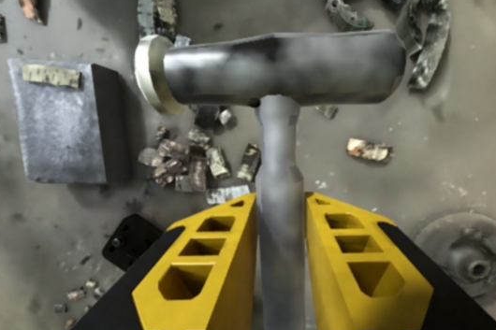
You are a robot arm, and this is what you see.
Q1. Relative to my fingertips, how far to the side is the curved metal strip at column 436, row 47, in metres? Use signs: + is left.
A1. -0.163

Q2. Is the grey metal block at column 57, row 119 leftward or rightward of the gripper?
A2. left

Q3. i need the depth for the loose fragment at column 148, row 159
Answer in metres.
A3. 0.252

Q4. Along the gripper's pointing direction, would the curved metal strip at column 436, row 47 lie beyond a 0.07 m advance? (Y/N)
A4. Y

Q5. The loose fragment at column 148, row 159 is on the left or the right of the end effector?
A5. left

Q6. Would the grey metal block at column 57, row 119 remain out ahead of the end effector after it moves 0.08 m forward? (Y/N)
A6. Y

